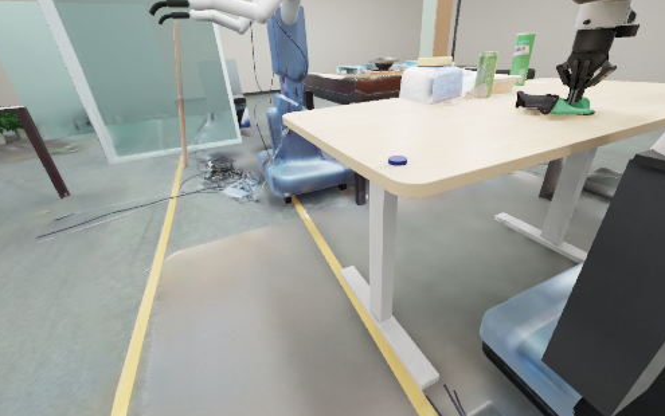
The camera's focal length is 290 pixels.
Where along the depth axis is the green chips tube near [520, 63], counting from the camera? Answer: 114.7 centimeters
Find the distance between the spot at pixel [617, 298] and the camera. Answer: 50.0 centimeters
is the spot at pixel [431, 114] closer than 140 centimeters to the camera Answer: yep
I need to know: is the green drink can near [485, 69] over 120 centimeters from the camera? Answer: nope
Give the depth of the spot at pixel [379, 313] relative to the camera. Answer: 103.4 centimeters
